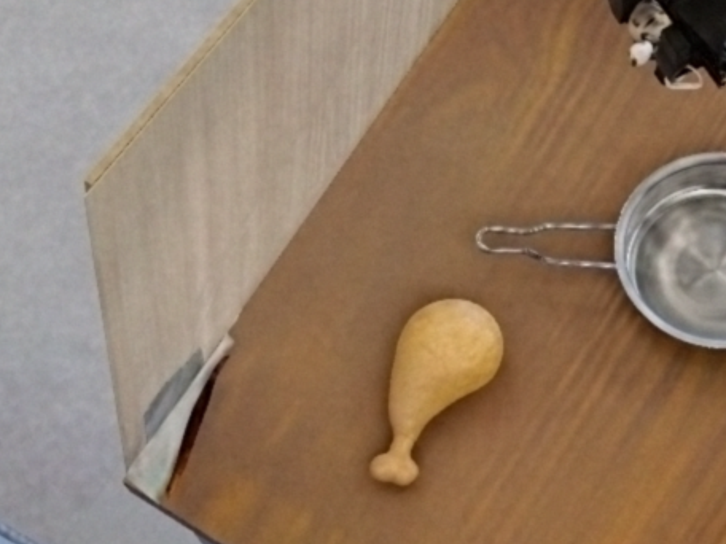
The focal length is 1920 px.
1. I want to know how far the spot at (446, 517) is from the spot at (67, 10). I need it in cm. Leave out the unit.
105.8
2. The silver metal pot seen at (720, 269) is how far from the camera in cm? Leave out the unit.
92.8
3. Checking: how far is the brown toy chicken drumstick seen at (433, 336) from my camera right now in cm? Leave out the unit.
89.1
